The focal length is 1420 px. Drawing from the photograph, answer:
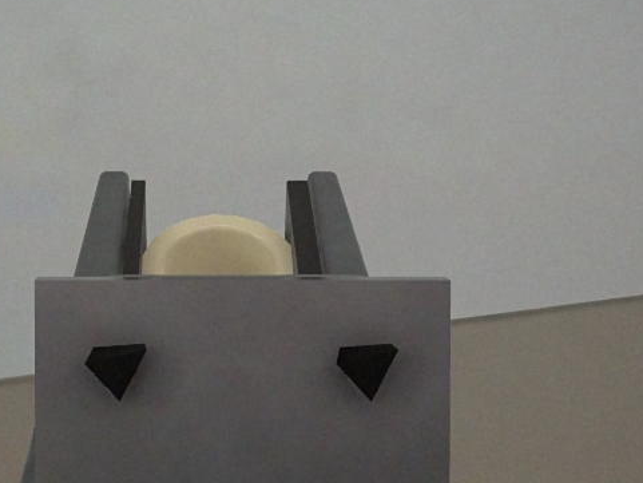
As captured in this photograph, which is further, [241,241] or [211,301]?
[241,241]

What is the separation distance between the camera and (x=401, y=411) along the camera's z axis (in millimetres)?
94

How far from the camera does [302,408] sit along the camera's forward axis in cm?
9.4

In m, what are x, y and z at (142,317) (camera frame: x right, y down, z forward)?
(-0.012, 0.005, 0.092)

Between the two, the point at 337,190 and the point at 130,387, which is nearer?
the point at 130,387

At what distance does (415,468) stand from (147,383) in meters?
0.018

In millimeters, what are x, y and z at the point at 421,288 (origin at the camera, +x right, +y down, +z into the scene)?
(6, 3, 94)

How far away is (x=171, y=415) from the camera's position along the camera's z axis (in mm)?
93

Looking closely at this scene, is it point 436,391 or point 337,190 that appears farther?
point 337,190

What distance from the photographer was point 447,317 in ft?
0.308

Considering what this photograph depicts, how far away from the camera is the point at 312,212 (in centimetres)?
19.5

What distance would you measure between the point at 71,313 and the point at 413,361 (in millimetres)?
22

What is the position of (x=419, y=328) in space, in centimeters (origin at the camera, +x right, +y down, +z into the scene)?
(0.6, 0.6, 9.4)

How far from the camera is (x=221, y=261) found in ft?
0.658

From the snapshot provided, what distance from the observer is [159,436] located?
9.3 cm

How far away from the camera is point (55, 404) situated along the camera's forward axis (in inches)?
3.63

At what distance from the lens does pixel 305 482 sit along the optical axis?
94mm
